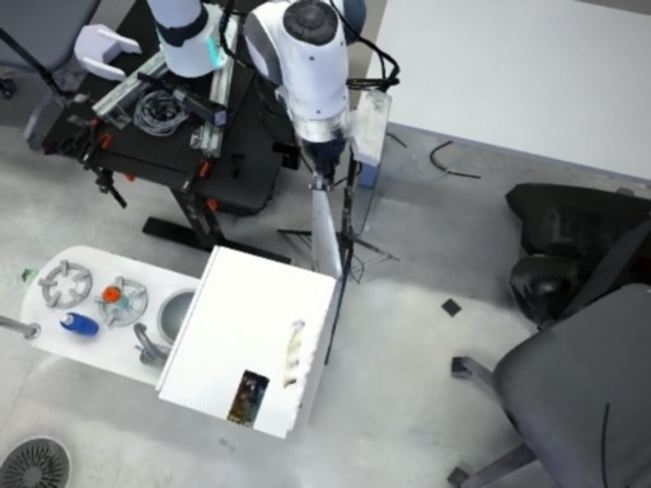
> Checking: how far is the faucet at (141, 332) from my camera right now?
A. 3.5 ft
B. 6.6 ft
A. 3.5 ft
> Camera distance of the white u-shaped bracket at (93, 42)?
A. 11.3 ft
B. 6.8 ft
C. 2.4 ft
D. 4.0 ft
D. 4.0 ft
> Quick check: how far is the white u-shaped bracket at (93, 42) from the scissors at (93, 126)?
A. 1.2 ft
B. 0.9 ft
B. 0.9 ft
> How far do you reckon the faucet at (141, 332) is from the coiled grey cable at (185, 111)?
A. 1.8 ft
B. 2.6 ft
A. 1.8 ft
> The blue bottle at (92, 328) closer than 5.3 ft to the lens?
A. Yes
B. No
A. Yes
> Measure how far the blue bottle at (92, 328) and pixel (89, 306) are from each other.
A. 0.3 ft
B. 0.5 ft
C. 0.7 ft
D. 1.0 ft
A. 0.3 ft
> More than 2 ft between the camera and the coiled grey cable at (185, 111)?
A. Yes
B. No
A. Yes
> What depth would a depth sensor at the camera report for the scissors at (93, 126)?
A. 3.8 ft
B. 2.1 ft
C. 0.6 ft
D. 1.2 ft
A. 3.8 ft
